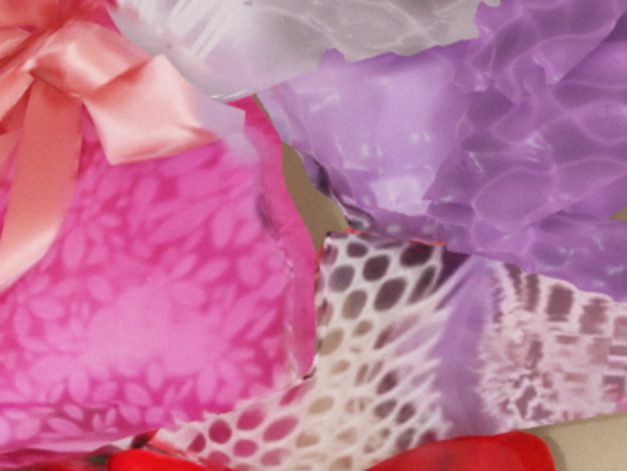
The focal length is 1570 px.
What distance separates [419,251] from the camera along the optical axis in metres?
0.807

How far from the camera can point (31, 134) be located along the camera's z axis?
0.789 m

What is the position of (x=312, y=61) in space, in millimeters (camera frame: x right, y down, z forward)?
(-1, -89, 807)

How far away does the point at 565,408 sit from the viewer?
0.769 metres

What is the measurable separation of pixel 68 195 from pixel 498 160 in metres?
0.212

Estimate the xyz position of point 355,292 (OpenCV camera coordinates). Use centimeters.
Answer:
(2.1, 2.9, 79.7)

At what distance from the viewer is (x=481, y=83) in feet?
2.592

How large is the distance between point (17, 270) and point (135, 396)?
8.6 centimetres

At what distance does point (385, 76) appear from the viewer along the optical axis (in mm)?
804

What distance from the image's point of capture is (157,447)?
797mm

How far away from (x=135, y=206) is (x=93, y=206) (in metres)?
0.021

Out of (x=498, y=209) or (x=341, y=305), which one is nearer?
(x=498, y=209)

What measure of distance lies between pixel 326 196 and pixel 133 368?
0.479 ft

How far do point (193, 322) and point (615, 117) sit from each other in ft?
0.732

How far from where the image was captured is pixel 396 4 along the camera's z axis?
80.9 cm

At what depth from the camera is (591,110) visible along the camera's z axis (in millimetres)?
760

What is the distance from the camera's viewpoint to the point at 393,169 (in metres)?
0.788

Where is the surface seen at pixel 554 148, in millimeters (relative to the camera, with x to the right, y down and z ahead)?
(112, -40, 749)

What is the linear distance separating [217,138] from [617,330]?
216mm
